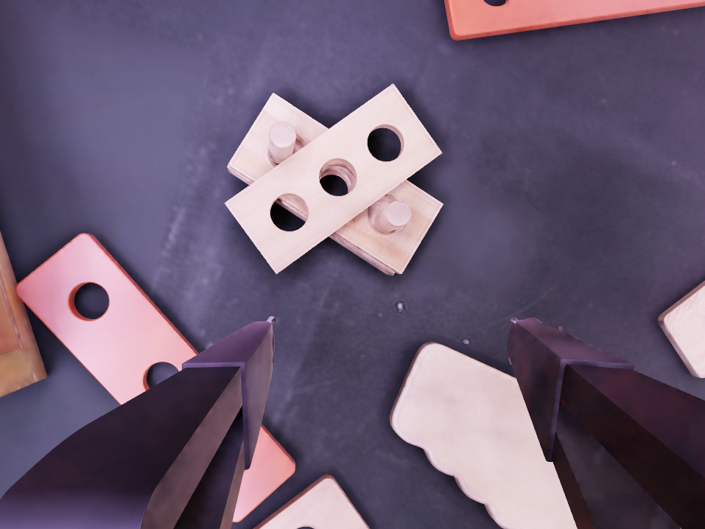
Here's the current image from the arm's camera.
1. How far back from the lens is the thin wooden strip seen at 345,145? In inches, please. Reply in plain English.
In camera coordinates, the thin wooden strip seen at 345,145 has a depth of 7.9 inches.
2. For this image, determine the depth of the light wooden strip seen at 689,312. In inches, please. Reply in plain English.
The distance between the lens and the light wooden strip seen at 689,312 is 9.2 inches.
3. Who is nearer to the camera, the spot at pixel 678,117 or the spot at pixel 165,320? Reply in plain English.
For the spot at pixel 678,117 versus the spot at pixel 165,320, closer to the camera is the spot at pixel 165,320.
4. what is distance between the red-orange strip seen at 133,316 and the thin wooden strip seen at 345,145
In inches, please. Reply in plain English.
Measured in 3D, the distance from the red-orange strip seen at 133,316 to the thin wooden strip seen at 345,145 is 3.6 inches.
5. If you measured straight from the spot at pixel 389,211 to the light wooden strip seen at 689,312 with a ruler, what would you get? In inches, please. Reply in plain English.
The estimated distance from the light wooden strip seen at 689,312 to the spot at pixel 389,211 is 5.2 inches.
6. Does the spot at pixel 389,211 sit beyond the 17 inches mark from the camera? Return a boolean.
false
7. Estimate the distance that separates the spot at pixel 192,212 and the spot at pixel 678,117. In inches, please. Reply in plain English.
The Euclidean distance from the spot at pixel 192,212 to the spot at pixel 678,117 measures 7.5 inches.
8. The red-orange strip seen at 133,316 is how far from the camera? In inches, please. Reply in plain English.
The red-orange strip seen at 133,316 has a depth from the camera of 8.1 inches.
